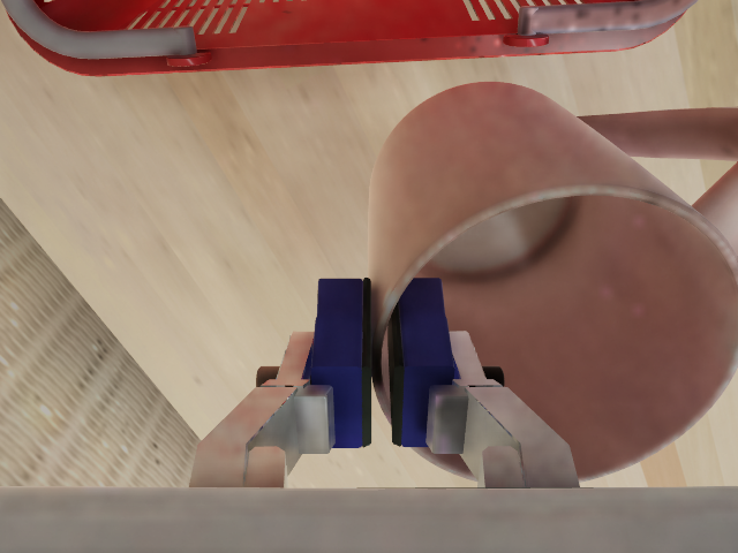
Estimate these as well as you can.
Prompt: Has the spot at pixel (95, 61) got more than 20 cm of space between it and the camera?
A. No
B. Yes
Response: B

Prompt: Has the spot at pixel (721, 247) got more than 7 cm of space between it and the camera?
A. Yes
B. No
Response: A

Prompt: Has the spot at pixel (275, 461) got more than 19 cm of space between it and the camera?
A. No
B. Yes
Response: A

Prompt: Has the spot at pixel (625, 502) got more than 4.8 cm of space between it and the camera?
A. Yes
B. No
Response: A

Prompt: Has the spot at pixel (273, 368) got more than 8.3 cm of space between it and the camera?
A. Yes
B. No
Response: A

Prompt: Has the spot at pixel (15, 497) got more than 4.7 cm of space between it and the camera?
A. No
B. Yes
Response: B

